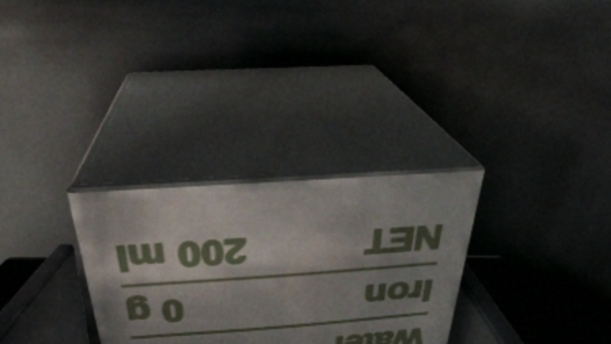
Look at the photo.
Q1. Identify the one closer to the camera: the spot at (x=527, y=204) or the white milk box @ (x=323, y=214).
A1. the white milk box @ (x=323, y=214)

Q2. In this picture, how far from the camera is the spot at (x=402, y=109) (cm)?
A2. about 6.1 cm

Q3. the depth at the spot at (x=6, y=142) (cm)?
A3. about 7.2 cm

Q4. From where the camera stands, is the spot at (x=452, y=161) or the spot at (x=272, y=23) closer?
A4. the spot at (x=452, y=161)

